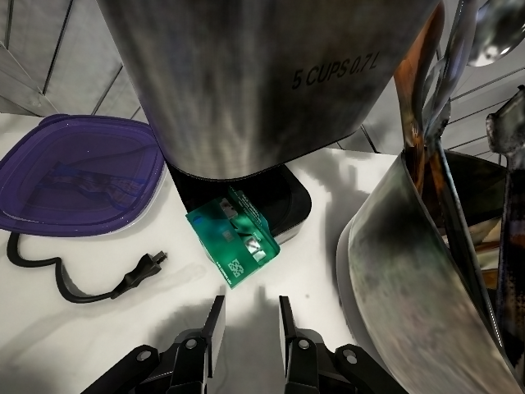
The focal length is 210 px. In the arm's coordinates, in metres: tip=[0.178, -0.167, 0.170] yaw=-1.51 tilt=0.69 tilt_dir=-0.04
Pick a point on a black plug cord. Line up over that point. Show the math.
Black plug cord: at (147, 262)
Going straight down, the gripper lands at: (248, 318)
Error right in the image ≈ -0.112 m
Error up in the image ≈ 0.051 m
Image right, in the arm's axes = (cos(yaw), sin(yaw)) = (cos(-1.51), sin(-1.51)) = (0.061, -0.998)
Image up, in the arm's axes = (-sin(yaw), cos(yaw)) = (0.998, 0.061)
Move = error right × image right + error up × image up = -0.112 × (0.061, -0.998) + 0.051 × (0.998, 0.061) = (0.044, 0.115) m
Goal = tip + move = (0.178, -0.167) + (0.044, 0.115) = (0.222, -0.052) m
Distance to move = √(0.044² + 0.115²) = 0.123 m
Already lined up (within 0.02 m)? 0.123 ≥ 0.02, so no
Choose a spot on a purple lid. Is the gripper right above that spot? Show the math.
Purple lid: at (69, 161)
Going straight down, the gripper lands at: (248, 318)
Error right in the image ≈ -0.223 m
Error up in the image ≈ 0.159 m
Image right, in the arm's axes = (cos(yaw), sin(yaw)) = (cos(-1.51), sin(-1.51)) = (0.061, -0.998)
Image up, in the arm's axes = (-sin(yaw), cos(yaw)) = (0.998, 0.061)
Move = error right × image right + error up × image up = -0.223 × (0.061, -0.998) + 0.159 × (0.998, 0.061) = (0.145, 0.232) m
Goal = tip + move = (0.178, -0.167) + (0.145, 0.232) = (0.323, 0.065) m
Distance to move = √(0.145² + 0.232²) = 0.274 m
Lined up (within 0.02 m)? 0.274 ≥ 0.02, so no
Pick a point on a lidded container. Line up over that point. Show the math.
Lidded container: at (140, 216)
Going straight down, the gripper lands at: (248, 318)
Error right in the image ≈ -0.124 m
Error up in the image ≈ 0.095 m
Image right, in the arm's axes = (cos(yaw), sin(yaw)) = (cos(-1.51), sin(-1.51)) = (0.061, -0.998)
Image up, in the arm's axes = (-sin(yaw), cos(yaw)) = (0.998, 0.061)
Move = error right × image right + error up × image up = -0.124 × (0.061, -0.998) + 0.095 × (0.998, 0.061) = (0.087, 0.130) m
Goal = tip + move = (0.178, -0.167) + (0.087, 0.130) = (0.265, -0.037) m
Distance to move = √(0.087² + 0.130²) = 0.156 m
Already lined up (within 0.02 m)? 0.156 ≥ 0.02, so no
